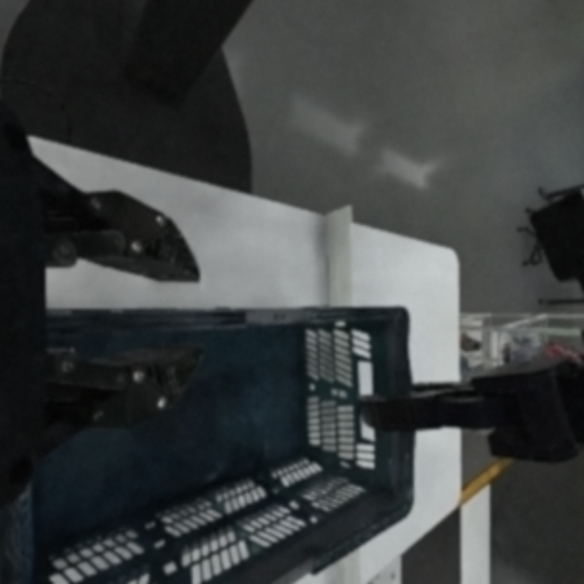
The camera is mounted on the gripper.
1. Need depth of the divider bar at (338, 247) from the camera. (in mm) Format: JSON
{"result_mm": 458}
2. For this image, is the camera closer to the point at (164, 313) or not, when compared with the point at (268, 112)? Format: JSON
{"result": true}
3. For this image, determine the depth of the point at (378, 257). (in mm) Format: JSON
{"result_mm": 553}
